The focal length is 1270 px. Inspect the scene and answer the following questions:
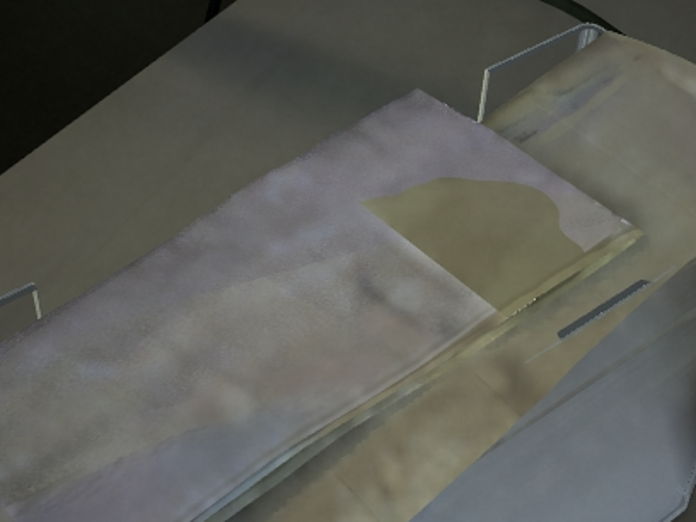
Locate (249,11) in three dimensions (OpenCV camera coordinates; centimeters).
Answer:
(-5.7, -14.5, 73.7)

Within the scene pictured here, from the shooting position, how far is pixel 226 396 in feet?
0.995

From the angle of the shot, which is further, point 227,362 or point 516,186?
point 516,186

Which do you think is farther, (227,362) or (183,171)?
(183,171)

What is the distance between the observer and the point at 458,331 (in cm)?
32.4

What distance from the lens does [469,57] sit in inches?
28.10

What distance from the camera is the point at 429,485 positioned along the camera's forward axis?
0.960 feet

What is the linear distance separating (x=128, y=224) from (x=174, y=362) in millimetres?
304

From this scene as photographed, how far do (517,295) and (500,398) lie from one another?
0.033 metres

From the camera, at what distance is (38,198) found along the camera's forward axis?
2.020 feet

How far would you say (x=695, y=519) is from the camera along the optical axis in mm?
499

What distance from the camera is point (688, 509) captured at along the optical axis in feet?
1.647

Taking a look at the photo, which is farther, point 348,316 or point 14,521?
point 348,316

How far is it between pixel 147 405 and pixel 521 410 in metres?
0.090

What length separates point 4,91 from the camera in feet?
6.786

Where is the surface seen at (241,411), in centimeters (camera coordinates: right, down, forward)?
(-2.5, 3.5, 29.9)

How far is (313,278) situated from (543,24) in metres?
0.449

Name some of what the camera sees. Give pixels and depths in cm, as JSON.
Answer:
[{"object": "green cable", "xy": [574, 9], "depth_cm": 68.5}]
